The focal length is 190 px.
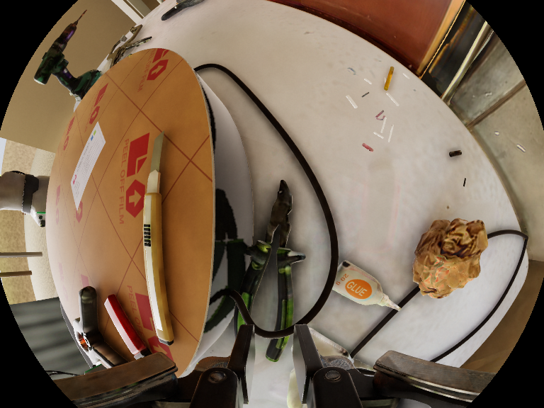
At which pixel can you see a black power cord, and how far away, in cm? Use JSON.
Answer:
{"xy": [261, 106], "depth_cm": 19.0}

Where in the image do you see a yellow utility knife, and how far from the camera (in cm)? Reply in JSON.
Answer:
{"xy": [151, 251], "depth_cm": 11.1}

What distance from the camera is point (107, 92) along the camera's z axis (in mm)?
172

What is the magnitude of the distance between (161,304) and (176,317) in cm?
1.5

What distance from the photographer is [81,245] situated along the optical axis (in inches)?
6.05

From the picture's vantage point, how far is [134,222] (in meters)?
0.128

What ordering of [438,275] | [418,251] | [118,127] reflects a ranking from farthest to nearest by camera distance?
[118,127] > [418,251] > [438,275]

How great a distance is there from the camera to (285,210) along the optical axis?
166mm

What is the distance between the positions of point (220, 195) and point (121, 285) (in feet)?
0.432

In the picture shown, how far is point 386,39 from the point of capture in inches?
7.39

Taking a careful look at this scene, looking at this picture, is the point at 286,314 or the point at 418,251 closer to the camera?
the point at 418,251

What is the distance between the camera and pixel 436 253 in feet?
0.354

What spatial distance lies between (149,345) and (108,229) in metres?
0.115

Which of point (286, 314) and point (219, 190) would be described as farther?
point (286, 314)

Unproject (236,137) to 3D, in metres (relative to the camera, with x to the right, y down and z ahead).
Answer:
(-0.035, -0.065, 0.178)

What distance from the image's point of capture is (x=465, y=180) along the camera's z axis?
13.8 cm

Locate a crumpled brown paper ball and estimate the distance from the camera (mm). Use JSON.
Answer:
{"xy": [440, 247], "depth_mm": 108}

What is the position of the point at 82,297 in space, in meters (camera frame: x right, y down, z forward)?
(-0.202, 0.100, 0.118)

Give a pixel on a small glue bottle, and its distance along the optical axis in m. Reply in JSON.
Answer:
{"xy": [368, 294], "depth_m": 0.144}

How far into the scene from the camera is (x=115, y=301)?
0.124m

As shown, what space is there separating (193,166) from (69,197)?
253mm
